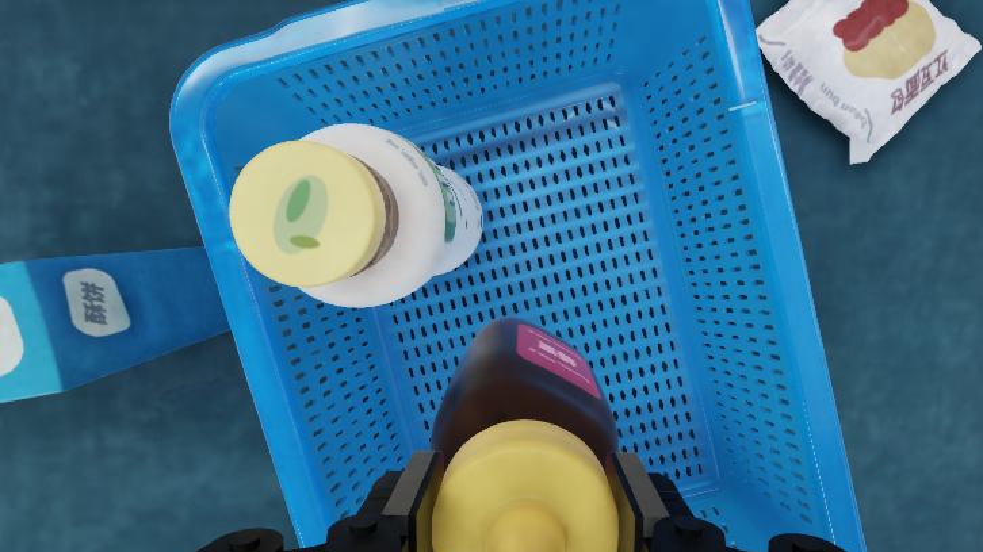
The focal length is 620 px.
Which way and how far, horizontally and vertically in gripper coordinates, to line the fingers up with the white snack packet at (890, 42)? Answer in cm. 20.3 cm to the right, 16.6 cm up.
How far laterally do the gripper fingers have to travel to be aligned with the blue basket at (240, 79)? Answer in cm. 13.2 cm to the left.
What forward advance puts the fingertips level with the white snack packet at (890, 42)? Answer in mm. ~218 mm.
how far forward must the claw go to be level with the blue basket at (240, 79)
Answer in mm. ~154 mm.
